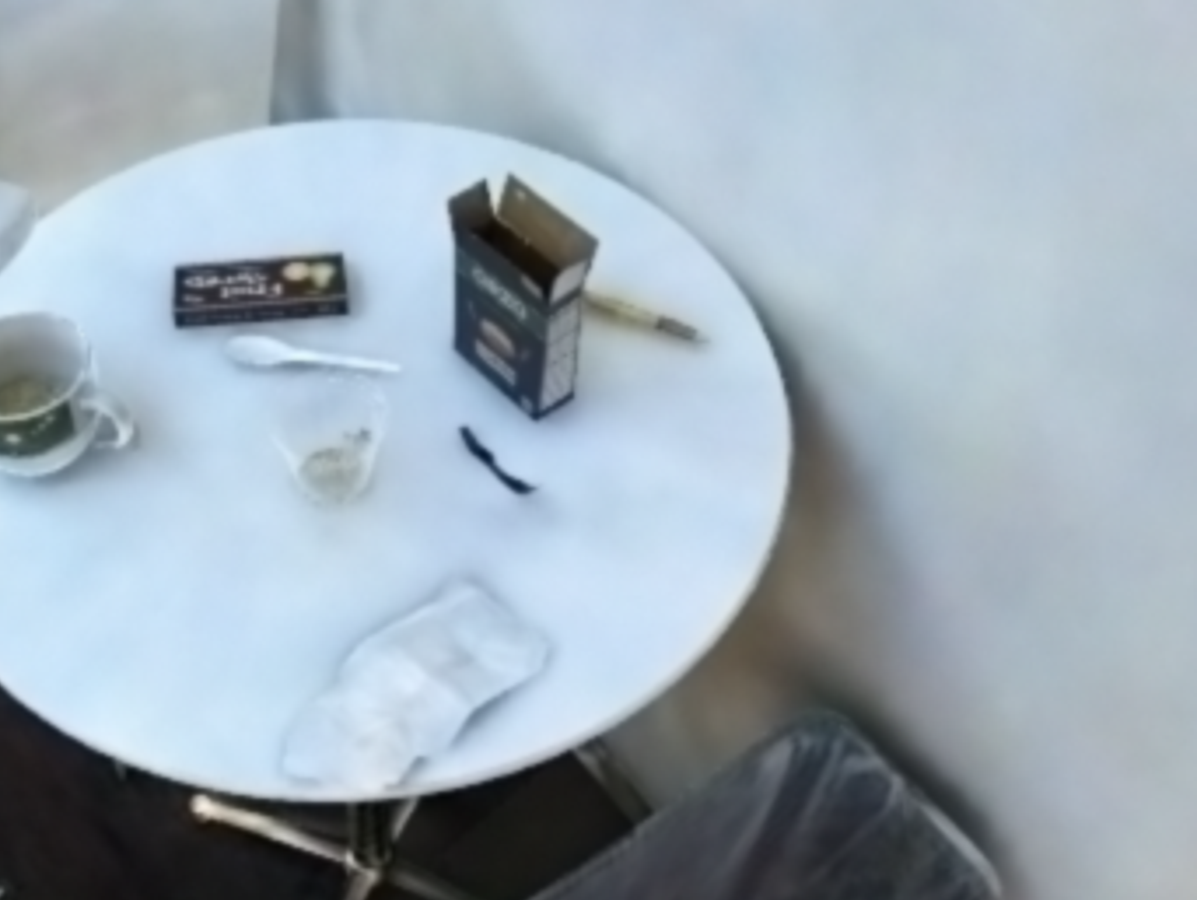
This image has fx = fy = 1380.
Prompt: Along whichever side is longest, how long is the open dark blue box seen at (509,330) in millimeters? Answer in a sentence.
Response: Physically, the open dark blue box seen at (509,330) is about 197 mm in length.

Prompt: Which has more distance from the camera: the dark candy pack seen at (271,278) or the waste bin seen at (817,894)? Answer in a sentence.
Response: Given the waste bin seen at (817,894) and the dark candy pack seen at (271,278), the farther one from the lens is the waste bin.

